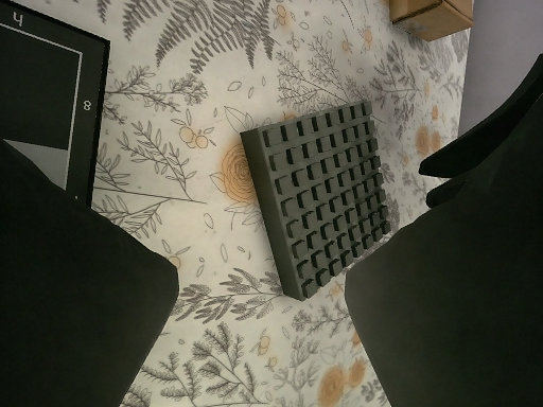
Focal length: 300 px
| further back: the dark grey studded block at [321, 194] or the spot at pixel [372, 386] | The spot at pixel [372, 386]. |
| deeper object, the spot at pixel [57, 373] vs the spot at pixel [291, 386] | The spot at pixel [291, 386]. |
| the spot at pixel [436, 131] depth from viewpoint | 41.3 cm. |
| the spot at pixel [436, 131]–the dark grey studded block at [321, 194] distance | 28.2 cm. |
| the spot at pixel [372, 386] to the spot at pixel [57, 373] dist | 36.2 cm. |
| distant one of the spot at pixel [389, 76], the spot at pixel [374, 320] | The spot at pixel [389, 76]. |
| the spot at pixel [144, 353] camera distance | 7.7 cm. |
